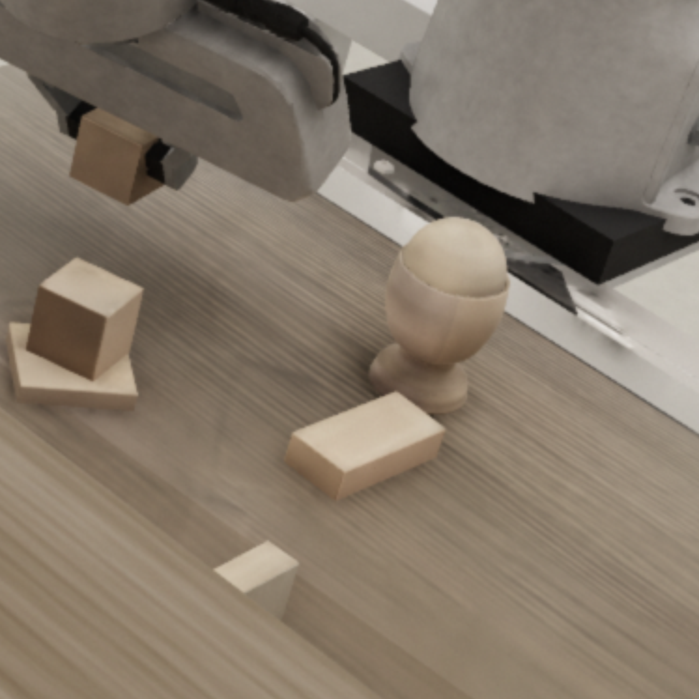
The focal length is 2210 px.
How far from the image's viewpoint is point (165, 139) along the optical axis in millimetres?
878

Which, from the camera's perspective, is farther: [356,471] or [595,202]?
[595,202]

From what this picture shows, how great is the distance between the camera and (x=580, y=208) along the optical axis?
1033 mm

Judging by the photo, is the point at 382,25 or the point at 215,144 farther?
the point at 382,25

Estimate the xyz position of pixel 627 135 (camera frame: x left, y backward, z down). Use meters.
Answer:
(-0.129, -1.028, -0.099)

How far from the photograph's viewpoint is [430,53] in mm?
1082

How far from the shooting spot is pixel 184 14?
81.8cm

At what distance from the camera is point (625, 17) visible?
1003mm

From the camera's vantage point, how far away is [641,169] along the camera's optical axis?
1.036m

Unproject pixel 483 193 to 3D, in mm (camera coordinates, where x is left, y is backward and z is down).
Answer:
(-64, -1054, -74)

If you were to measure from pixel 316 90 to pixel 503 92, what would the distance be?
0.745ft

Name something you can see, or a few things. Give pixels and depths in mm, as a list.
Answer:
- flat square wooden block [111,389]: 847 mm
- wooden egg cup [440,341]: 881 mm
- wooden cube [70,299]: 837 mm

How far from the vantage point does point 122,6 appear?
0.796 meters

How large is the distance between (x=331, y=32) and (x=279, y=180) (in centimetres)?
50.5

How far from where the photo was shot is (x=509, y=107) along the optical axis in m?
1.029

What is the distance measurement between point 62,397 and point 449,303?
6.13 inches

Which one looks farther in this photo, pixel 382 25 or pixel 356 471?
pixel 382 25

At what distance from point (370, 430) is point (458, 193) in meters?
0.237
